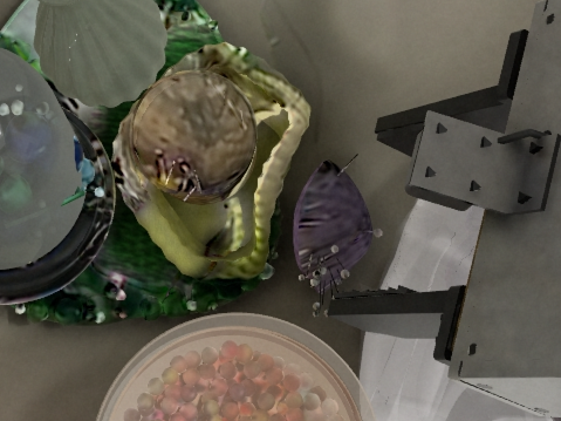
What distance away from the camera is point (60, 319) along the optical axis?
70.0 cm

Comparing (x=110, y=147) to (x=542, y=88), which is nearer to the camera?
(x=542, y=88)

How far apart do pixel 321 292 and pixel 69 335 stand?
0.110m

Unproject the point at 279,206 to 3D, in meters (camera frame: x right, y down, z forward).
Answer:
(-0.001, -0.001, 0.713)

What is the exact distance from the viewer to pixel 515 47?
1.977 feet

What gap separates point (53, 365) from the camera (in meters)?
0.710

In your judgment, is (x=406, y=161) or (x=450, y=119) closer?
(x=450, y=119)

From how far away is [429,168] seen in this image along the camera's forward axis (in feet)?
1.835

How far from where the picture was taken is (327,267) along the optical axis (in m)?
0.685

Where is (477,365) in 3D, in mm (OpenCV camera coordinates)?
(65, 51, 549)

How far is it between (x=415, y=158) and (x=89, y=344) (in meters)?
0.203

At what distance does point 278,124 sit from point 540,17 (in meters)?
0.151

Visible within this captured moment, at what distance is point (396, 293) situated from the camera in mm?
615

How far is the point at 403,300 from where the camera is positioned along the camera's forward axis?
1.999 feet

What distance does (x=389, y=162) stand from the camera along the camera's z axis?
2.357 ft

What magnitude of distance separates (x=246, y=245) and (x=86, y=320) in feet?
0.248

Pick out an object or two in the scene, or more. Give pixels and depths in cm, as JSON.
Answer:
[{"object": "brown round pincushion", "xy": [211, 127], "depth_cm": 67.0}, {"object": "purple pincushion", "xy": [328, 216], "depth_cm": 67.1}, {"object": "small glass vase", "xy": [83, 13], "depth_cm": 64.2}, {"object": "clear container", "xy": [19, 283], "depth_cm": 68.6}]
